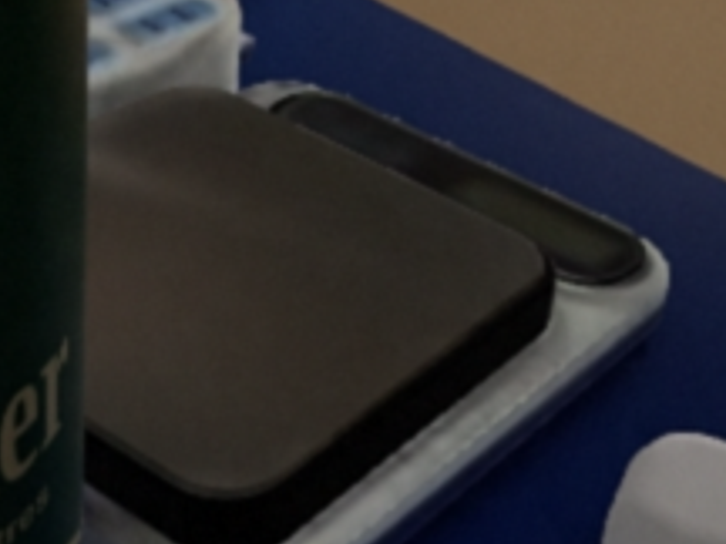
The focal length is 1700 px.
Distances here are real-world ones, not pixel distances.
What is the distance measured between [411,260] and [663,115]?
5.794 feet

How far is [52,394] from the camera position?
0.781ft

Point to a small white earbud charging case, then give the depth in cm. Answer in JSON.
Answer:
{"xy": [683, 502], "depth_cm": 38.2}

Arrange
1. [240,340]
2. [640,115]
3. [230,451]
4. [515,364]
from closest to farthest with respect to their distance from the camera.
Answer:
[230,451] → [240,340] → [515,364] → [640,115]

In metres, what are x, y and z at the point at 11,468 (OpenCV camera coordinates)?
(-0.048, 0.027, 0.233)

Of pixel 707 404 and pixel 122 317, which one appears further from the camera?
pixel 707 404

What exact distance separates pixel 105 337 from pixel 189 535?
57 mm

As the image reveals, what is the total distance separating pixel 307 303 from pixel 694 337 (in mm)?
122

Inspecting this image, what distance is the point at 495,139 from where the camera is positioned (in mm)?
553

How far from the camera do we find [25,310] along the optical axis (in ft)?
0.728

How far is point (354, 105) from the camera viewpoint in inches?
20.56

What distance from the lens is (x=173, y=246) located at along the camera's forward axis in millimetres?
426

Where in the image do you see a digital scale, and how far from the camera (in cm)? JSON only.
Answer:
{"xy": [280, 458], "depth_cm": 36.4}

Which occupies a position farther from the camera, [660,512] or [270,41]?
[270,41]

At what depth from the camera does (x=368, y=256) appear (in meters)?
0.428

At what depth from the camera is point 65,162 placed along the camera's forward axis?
221mm

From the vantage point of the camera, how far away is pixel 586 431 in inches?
17.18

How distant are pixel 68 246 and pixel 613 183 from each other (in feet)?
1.079

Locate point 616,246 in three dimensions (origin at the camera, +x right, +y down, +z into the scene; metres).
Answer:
(0.069, -0.007, 0.469)
